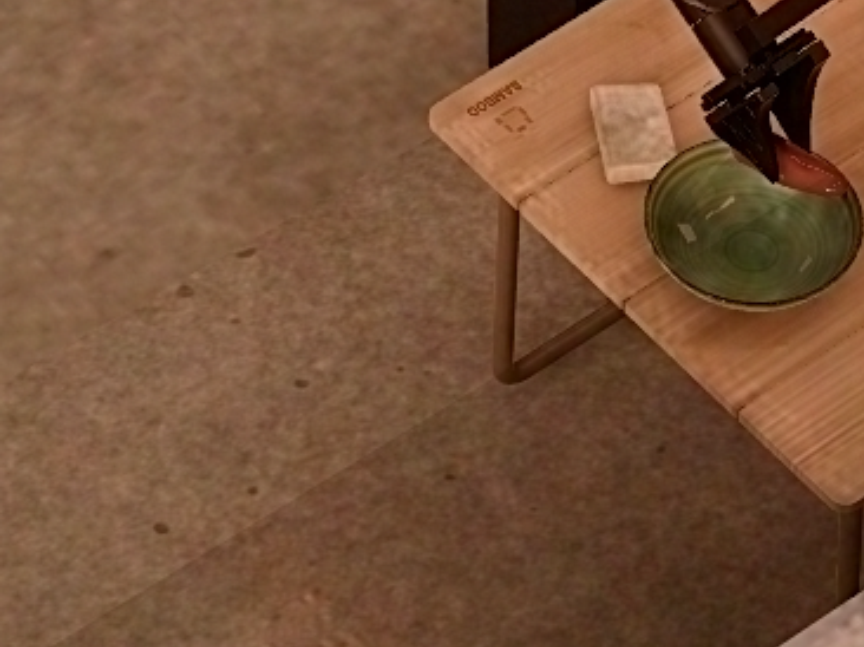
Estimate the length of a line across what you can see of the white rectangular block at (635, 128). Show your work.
Actual span ≈ 6.7 cm
Edges: (597, 137), (667, 122)
Span in pixels = √((667 − 597)² + (137 − 122)²) = 72 px
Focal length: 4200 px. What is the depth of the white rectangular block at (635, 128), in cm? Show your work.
Depth = focal length × actual span ÷ span in pixels = 4200 × 6.7 ÷ 72 = 390.8 cm
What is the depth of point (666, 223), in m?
3.81
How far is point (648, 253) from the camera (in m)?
3.82
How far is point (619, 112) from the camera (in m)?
3.90
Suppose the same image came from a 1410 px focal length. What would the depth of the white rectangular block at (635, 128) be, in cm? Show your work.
Depth = focal length × actual span ÷ span in pixels = 1410 × 6.7 ÷ 72 = 131.2 cm
